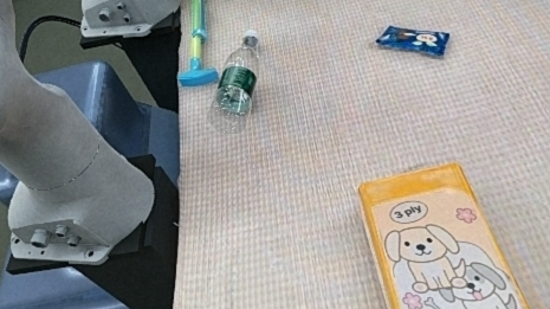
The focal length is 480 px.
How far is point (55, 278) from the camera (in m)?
1.095
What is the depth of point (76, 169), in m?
0.592
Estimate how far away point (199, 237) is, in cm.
68.3
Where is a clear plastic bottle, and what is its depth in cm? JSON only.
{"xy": [240, 77], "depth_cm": 77.9}
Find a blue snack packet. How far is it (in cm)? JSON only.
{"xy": [422, 42], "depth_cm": 81.6}
